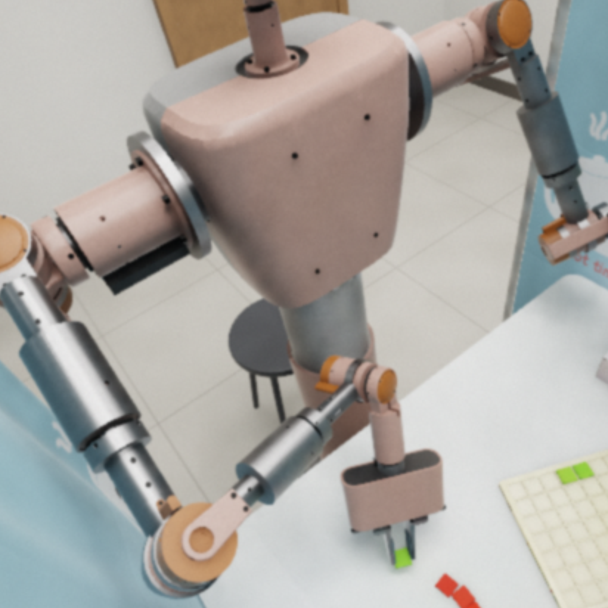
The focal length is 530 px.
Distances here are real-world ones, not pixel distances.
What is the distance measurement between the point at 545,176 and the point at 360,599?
765 mm

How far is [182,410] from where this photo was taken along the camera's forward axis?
200.0cm

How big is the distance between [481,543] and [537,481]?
145 mm

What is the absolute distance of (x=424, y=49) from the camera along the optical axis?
772 mm

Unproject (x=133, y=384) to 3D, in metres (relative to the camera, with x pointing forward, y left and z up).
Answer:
(2.134, 0.688, -0.328)

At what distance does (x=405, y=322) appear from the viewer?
211.9 cm

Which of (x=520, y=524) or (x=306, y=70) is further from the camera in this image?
(x=520, y=524)

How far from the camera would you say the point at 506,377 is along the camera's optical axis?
100.3 centimetres

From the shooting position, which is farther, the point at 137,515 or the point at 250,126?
the point at 250,126

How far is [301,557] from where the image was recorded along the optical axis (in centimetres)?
83.2

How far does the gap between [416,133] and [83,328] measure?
0.539m

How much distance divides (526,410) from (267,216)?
619 mm

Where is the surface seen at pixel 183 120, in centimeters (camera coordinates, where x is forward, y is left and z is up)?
(60.0, 13.2, 20.0)

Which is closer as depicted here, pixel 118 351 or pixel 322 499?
pixel 322 499

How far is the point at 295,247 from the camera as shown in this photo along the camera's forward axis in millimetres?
709

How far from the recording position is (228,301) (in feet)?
7.810

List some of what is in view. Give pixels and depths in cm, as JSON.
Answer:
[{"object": "grid board", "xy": [580, 533], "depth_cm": 77.6}]

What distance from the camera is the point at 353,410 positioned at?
42.54 inches
